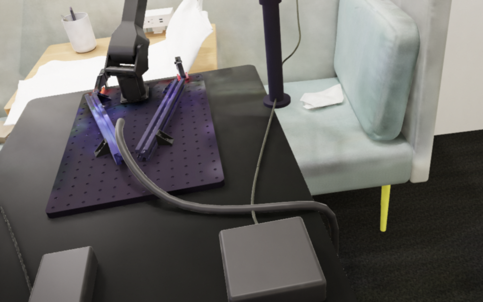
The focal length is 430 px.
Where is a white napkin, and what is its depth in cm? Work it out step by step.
Pixel: (322, 101)
Endpoints: (304, 103), (342, 92)
Span in pixels = √((342 - 304)² + (103 - 92)²) = 40 px
Physical span ≈ 15.3 cm
Depth = focal length · physical span / span in pixels = 430 · 15.3 / 40 = 164.5 cm
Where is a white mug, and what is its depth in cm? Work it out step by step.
Pixel: (83, 42)
Endpoints: (75, 20), (85, 52)
Span in pixels = √((85 - 75)² + (52 - 20)²) = 34 px
Physical span ≈ 11.9 cm
Depth = focal length · physical span / span in pixels = 430 · 11.9 / 34 = 150.5 cm
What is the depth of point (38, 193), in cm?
78.7
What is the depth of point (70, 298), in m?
0.542
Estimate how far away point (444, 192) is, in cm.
187.1
